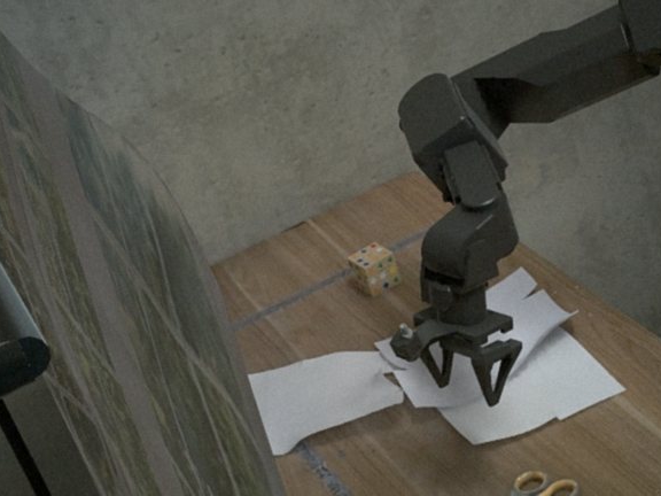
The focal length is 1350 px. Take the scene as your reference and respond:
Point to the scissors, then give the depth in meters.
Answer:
(544,478), 1.614 meters

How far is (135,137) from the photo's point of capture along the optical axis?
2.208 m

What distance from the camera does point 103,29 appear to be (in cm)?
212.7

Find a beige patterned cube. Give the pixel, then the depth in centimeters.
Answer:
[375, 263], 207.5 centimeters

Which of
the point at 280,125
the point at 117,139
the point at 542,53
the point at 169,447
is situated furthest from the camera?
the point at 280,125

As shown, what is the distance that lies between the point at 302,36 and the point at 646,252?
0.890 m

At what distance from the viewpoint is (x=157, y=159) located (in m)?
2.235

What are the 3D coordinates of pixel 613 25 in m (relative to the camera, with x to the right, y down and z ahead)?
(0.329, -0.259, 1.575)

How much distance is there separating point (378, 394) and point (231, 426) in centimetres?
120.7

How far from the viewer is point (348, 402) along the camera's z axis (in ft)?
6.135

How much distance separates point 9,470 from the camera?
7.617 feet

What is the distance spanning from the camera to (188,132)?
2.241 m

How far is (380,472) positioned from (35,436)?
32.47 inches

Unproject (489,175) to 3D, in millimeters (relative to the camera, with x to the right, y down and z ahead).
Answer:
(183, -84, 1555)

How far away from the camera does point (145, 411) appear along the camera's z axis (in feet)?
3.370

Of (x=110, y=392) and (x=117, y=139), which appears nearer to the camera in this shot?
(x=117, y=139)

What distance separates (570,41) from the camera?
1.616 meters

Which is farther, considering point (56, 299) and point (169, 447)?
point (56, 299)

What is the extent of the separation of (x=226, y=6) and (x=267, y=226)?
397 millimetres
